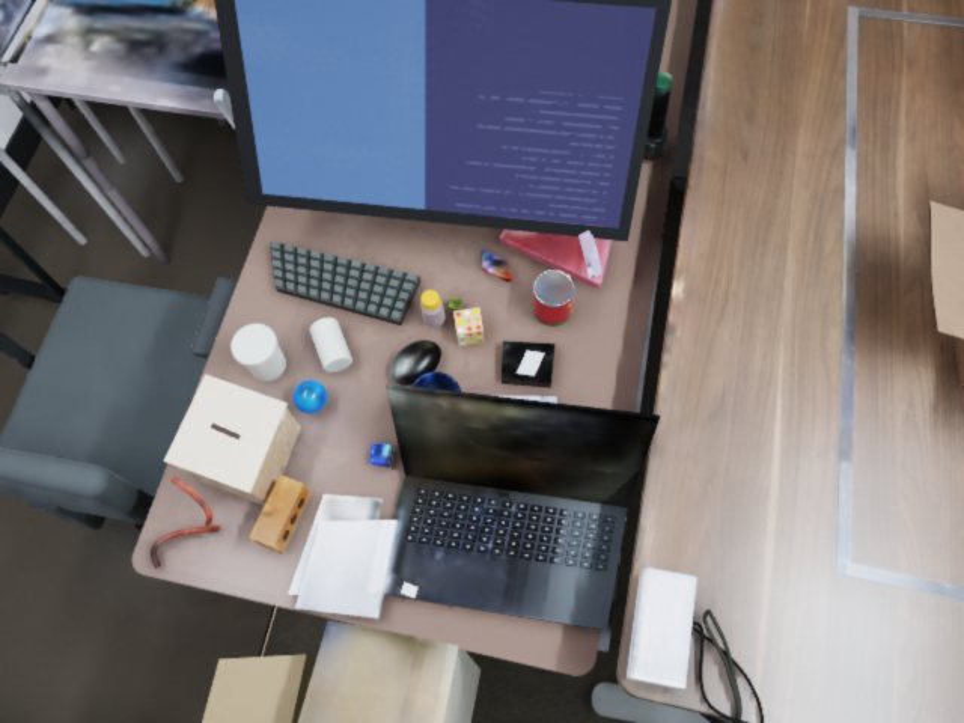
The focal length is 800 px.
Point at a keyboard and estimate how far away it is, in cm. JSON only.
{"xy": [386, 288], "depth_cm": 140.5}
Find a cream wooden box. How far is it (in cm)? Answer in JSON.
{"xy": [240, 433], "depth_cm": 120.9}
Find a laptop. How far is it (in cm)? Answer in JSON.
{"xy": [561, 473], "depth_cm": 120.6}
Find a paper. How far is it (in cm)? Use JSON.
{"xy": [362, 511], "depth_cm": 126.1}
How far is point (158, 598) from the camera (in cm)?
196.1
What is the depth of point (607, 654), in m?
1.89
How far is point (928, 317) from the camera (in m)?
1.23
